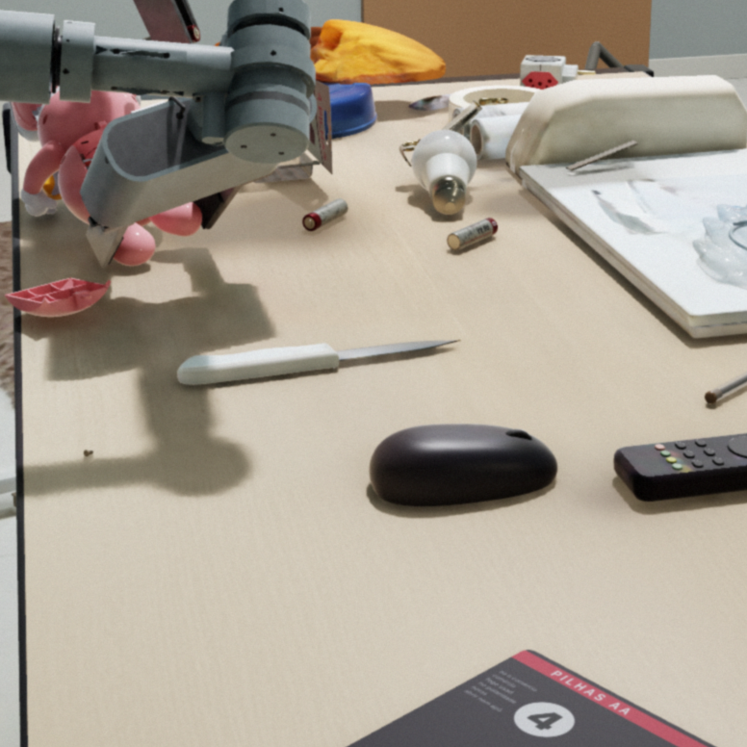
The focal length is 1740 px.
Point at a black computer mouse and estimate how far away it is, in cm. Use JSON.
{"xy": [465, 450], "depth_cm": 94.6}
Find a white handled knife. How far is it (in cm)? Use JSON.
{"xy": [305, 356], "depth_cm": 111.8}
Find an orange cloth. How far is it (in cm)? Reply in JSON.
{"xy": [390, 58], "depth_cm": 170.6}
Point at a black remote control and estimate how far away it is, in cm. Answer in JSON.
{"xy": [688, 463], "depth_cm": 95.0}
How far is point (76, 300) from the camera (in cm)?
120.5
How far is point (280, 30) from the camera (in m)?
1.031
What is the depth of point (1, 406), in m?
2.951
